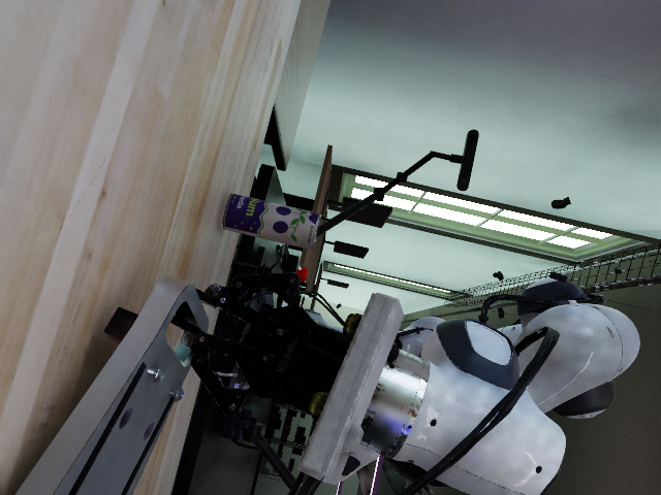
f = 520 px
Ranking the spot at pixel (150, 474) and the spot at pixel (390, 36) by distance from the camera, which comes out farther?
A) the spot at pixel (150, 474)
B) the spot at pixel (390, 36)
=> B) the spot at pixel (390, 36)
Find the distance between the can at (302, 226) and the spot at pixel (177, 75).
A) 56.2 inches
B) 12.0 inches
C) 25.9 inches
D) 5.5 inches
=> B) 12.0 inches
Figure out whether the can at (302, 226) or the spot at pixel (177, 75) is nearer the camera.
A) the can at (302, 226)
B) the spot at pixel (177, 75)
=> B) the spot at pixel (177, 75)
